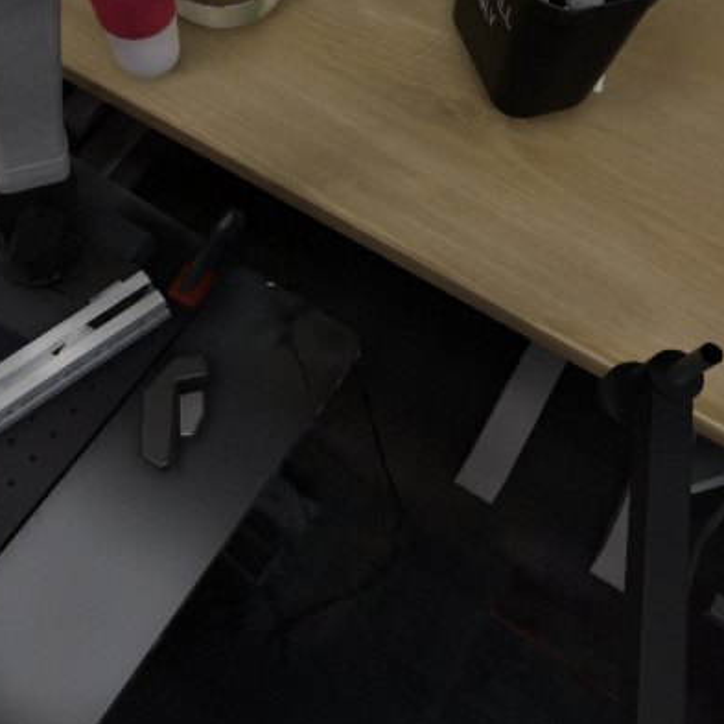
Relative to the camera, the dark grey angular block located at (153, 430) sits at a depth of 60.9 centimetres.
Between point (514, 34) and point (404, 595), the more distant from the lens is point (404, 595).
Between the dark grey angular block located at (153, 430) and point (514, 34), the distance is 46.8 centimetres.
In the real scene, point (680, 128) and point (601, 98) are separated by 8.3 centimetres, point to point.
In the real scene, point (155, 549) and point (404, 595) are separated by 78.8 centimetres, point to point.
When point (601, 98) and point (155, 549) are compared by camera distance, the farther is point (601, 98).
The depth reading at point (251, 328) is 67.0 centimetres.
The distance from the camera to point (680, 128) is 73.7 centimetres.
